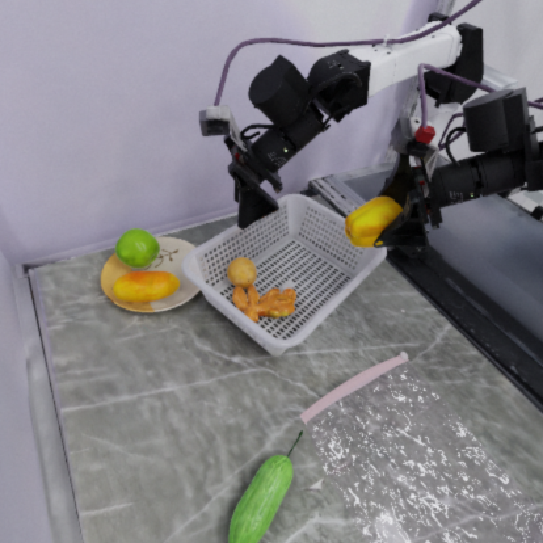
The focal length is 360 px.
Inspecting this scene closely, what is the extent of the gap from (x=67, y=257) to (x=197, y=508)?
0.59m

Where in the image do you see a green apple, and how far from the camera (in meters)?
[130, 243], 0.712 meters

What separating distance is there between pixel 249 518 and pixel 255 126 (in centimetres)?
51.5

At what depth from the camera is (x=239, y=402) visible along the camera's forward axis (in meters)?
0.60

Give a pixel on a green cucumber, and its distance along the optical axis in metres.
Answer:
(255, 525), 0.454 metres

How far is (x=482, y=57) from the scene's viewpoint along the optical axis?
56.3 centimetres

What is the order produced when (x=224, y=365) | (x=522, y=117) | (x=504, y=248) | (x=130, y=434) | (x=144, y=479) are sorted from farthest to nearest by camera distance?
(x=504, y=248) > (x=224, y=365) > (x=130, y=434) > (x=144, y=479) > (x=522, y=117)

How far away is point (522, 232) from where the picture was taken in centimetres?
98.8

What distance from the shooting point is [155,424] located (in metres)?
0.57

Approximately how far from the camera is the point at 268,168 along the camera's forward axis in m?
0.56

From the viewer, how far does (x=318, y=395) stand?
618 millimetres

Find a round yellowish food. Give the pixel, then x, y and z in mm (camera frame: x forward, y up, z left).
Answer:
(240, 276), at (711, -8, 59)

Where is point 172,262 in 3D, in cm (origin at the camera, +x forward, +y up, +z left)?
(78.6, 1.9, 21.0)

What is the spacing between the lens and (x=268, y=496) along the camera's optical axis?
0.47 meters

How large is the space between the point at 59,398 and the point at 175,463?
21.1 cm

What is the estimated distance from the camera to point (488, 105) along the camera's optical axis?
1.334ft

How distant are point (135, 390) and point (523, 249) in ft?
3.23

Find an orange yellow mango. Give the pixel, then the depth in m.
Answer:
(138,287), 0.672 m

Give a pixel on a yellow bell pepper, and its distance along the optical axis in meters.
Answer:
[361,223], 0.531 meters

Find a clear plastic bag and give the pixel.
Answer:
[400,508]

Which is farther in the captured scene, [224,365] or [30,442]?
[224,365]

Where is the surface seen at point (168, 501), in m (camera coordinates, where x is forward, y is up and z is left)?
(0.501, -0.306, 0.136)

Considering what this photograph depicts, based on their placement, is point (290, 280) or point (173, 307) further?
point (290, 280)
